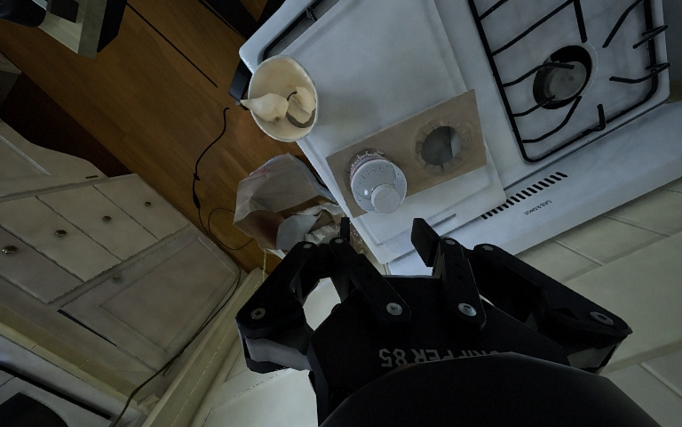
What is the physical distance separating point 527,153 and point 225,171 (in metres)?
1.51

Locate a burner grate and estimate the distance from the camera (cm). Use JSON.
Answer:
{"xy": [654, 83], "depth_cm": 35.7}

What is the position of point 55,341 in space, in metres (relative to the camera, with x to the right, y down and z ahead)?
(-1.023, 0.457, 0.721)

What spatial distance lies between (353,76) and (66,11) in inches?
22.30

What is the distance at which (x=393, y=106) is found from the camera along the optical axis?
34.2cm

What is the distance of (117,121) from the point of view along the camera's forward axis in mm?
1267

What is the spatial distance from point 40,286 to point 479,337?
1413 mm

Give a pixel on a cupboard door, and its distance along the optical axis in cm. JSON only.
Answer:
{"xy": [176, 310], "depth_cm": 109.8}

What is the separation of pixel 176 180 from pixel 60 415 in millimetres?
1175

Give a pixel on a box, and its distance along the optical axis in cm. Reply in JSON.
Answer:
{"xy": [427, 153], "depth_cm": 36.5}

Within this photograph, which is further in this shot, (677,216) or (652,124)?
(652,124)

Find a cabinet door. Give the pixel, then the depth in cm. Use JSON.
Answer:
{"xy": [23, 156], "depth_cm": 96.0}

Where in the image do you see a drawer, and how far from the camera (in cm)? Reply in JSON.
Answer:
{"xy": [154, 223], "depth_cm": 126.9}

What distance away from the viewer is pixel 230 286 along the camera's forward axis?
1448mm

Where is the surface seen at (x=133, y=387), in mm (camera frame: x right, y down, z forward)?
(-830, 695, 806)

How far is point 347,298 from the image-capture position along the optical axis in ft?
0.28

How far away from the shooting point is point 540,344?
0.217ft

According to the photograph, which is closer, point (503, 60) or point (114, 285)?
point (503, 60)

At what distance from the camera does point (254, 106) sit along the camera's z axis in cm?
24.4

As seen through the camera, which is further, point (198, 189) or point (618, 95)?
point (198, 189)

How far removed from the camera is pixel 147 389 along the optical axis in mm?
851

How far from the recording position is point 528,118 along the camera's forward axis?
1.329ft
